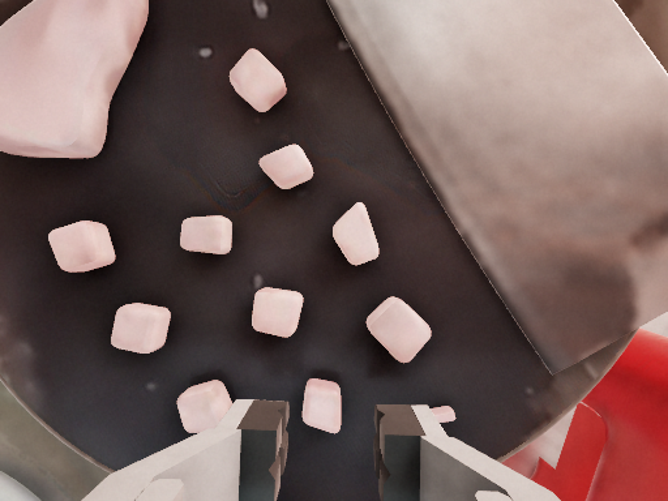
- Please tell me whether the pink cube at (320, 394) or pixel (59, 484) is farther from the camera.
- Pixel (59, 484).
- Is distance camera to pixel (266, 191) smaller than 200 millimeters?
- yes
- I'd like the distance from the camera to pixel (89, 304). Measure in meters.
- Close to 0.111 meters.
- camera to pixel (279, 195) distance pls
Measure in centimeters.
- It's roughly 11.2 centimeters from the lens.
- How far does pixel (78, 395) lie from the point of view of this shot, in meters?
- I'd estimate 0.109 meters.
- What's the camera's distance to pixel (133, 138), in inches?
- 4.5 inches, roughly.
